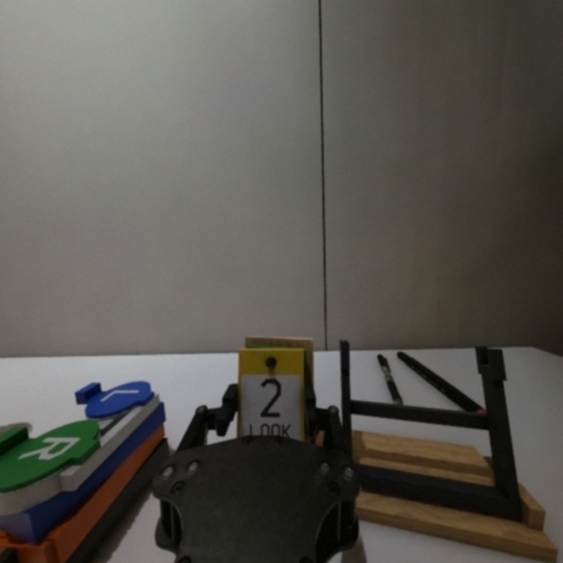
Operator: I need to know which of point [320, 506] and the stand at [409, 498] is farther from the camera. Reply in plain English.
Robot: Seen from the camera, of point [320, 506] and the stand at [409, 498] the further one is the stand at [409, 498].
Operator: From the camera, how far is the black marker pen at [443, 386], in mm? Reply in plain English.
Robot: In this image, the depth of the black marker pen at [443, 386] is roughly 238 millimetres.
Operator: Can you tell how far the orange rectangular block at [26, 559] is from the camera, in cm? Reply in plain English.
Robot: From the viewpoint of this photo, the orange rectangular block at [26, 559] is 9.7 centimetres away.
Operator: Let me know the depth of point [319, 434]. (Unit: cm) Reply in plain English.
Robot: The camera is separated from point [319, 434] by 18.1 centimetres.
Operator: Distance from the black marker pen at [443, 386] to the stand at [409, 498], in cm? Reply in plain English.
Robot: The estimated distance from the black marker pen at [443, 386] to the stand at [409, 498] is 17.4 centimetres.
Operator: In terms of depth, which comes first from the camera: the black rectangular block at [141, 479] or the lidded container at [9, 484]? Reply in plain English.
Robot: Of the black rectangular block at [141, 479] and the lidded container at [9, 484], the one in front from the camera's view is the lidded container.
